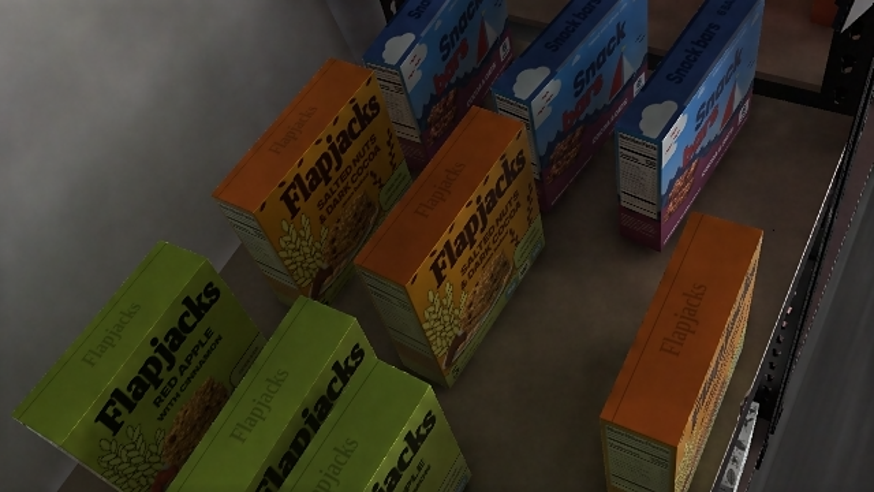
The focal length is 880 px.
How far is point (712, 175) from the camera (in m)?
0.74
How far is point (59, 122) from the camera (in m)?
0.65
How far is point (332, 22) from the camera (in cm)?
90.8
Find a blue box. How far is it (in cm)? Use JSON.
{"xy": [663, 187], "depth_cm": 64.6}
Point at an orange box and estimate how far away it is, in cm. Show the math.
Location: (495, 222)
Endpoints: (392, 339), (527, 134)
Size in the image = sqrt((527 - 392)^2 + (339 - 134)^2) = 245 px
Actual size: about 17.6 cm
Depth = focal length * actual size / size in the image = 880 * 17.6 / 245 = 63.2 cm
